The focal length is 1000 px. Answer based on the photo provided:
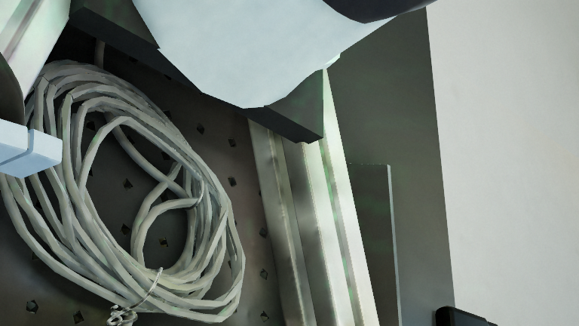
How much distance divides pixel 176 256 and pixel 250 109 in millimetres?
89

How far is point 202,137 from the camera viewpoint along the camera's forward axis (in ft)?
1.88

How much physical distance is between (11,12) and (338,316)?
0.24m

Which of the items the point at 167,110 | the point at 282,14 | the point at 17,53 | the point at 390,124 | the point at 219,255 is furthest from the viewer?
the point at 390,124

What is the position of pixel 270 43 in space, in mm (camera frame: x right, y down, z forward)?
(-9, -59, 488)

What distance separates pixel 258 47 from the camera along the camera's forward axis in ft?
1.61

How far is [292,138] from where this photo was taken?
0.57 meters

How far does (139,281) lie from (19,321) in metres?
0.06

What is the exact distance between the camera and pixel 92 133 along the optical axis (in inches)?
20.12

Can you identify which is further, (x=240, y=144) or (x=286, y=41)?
(x=240, y=144)

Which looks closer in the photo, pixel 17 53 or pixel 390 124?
pixel 17 53

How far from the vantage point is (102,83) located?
511mm

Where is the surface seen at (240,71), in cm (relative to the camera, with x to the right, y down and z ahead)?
(-2.5, -4.6, 50.2)

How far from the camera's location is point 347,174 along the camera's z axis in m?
0.60

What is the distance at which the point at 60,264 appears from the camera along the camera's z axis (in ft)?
1.49

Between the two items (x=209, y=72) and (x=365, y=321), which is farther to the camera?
(x=365, y=321)

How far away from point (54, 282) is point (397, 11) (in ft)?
0.68

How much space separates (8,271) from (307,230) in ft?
0.60

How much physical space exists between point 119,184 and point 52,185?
60 mm

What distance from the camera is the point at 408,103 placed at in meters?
0.78

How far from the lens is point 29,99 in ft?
1.60

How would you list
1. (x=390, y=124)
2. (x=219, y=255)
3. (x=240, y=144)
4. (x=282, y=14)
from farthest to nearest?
(x=390, y=124), (x=240, y=144), (x=219, y=255), (x=282, y=14)

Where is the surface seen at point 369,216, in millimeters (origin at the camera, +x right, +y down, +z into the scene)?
(54, 36, 671)
